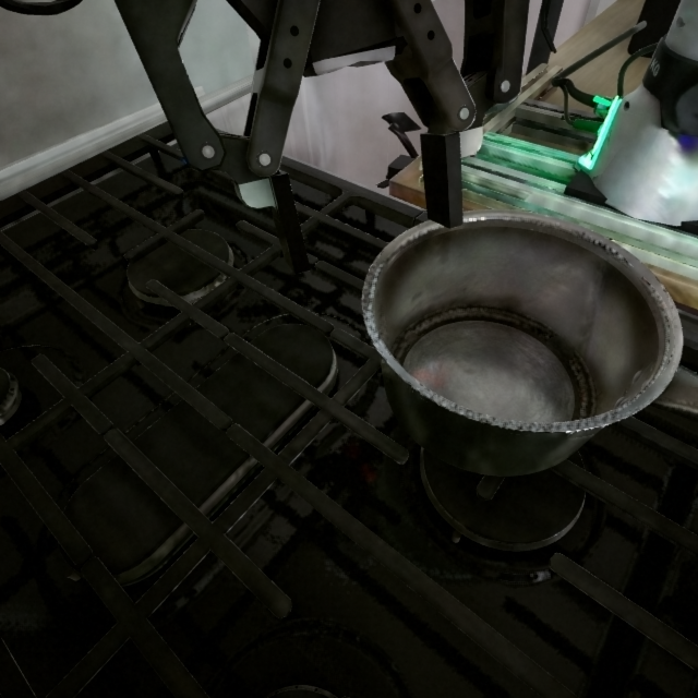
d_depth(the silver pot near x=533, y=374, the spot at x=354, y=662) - 1.7 inches
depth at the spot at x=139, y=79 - 23.5 inches
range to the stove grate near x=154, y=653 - 8.2 inches
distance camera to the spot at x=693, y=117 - 15.7 inches
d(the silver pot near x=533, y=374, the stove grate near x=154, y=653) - 10.2 inches
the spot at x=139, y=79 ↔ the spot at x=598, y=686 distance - 30.4 inches
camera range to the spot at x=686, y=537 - 9.0 inches
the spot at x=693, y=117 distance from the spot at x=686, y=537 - 14.8 inches
